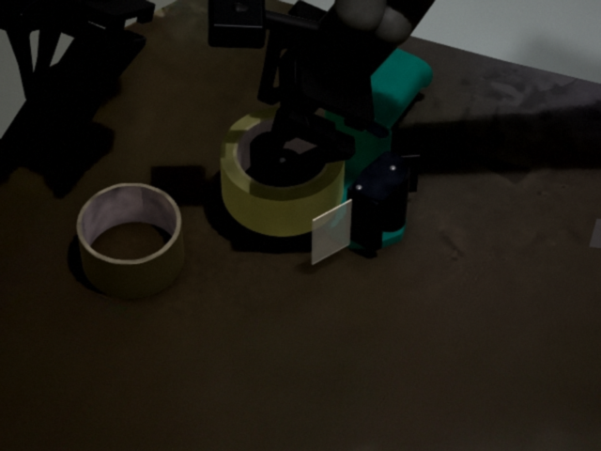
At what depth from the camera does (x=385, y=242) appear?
1357 mm

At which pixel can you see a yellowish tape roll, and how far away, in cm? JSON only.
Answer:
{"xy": [272, 214], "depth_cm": 131.4}

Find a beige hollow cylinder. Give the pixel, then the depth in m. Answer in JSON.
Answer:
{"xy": [150, 282], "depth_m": 1.315}

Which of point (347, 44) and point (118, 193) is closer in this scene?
point (347, 44)

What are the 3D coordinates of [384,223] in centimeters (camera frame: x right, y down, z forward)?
(6.9, -0.2, 135.0)

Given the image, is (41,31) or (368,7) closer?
(368,7)

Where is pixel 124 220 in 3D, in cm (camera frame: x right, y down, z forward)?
(-14.8, -0.4, 137.4)

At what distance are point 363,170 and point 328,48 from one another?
13.9 centimetres

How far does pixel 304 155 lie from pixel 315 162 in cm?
1.1

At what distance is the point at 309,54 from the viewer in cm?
122.6

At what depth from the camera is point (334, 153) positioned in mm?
1239

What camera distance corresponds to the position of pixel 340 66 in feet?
3.981

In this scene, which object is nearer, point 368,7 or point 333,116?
point 368,7

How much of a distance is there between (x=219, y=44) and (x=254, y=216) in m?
0.178

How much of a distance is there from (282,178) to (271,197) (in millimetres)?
37

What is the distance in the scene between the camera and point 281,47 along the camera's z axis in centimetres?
129.0

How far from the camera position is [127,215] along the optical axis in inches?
53.92

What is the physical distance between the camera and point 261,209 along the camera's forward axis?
1.313 m

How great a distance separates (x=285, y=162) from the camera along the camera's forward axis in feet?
4.185
